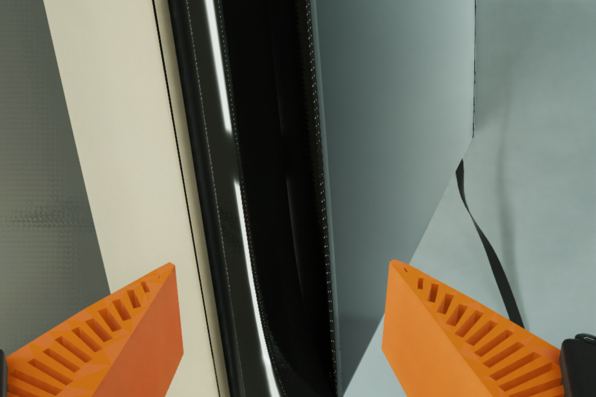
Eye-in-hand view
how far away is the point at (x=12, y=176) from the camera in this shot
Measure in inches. Roughly 7.7 in
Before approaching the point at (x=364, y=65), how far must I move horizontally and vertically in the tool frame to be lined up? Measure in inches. Right 1.5 in, up 2.1 in
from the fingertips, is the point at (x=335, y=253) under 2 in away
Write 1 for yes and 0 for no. 0
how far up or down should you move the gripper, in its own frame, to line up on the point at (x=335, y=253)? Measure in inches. Down 0.5 in
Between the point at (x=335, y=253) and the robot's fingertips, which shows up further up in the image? The point at (x=335, y=253)
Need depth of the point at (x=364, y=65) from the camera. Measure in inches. Roughly 7.5 in
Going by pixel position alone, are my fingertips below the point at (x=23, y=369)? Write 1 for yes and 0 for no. 0
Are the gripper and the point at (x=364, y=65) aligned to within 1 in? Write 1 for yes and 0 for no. 0
